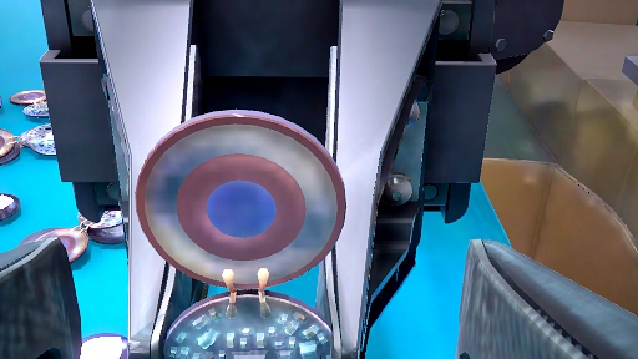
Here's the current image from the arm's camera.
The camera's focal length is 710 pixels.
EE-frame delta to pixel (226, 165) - 0.004m left, then 0.011m up, then 0.010m forward
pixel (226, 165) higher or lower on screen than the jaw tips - higher
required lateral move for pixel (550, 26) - right
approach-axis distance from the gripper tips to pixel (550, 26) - 0.189m
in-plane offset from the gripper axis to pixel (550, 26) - 0.089m right, then 0.025m down
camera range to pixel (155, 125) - 0.118m
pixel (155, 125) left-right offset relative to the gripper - 0.021m left
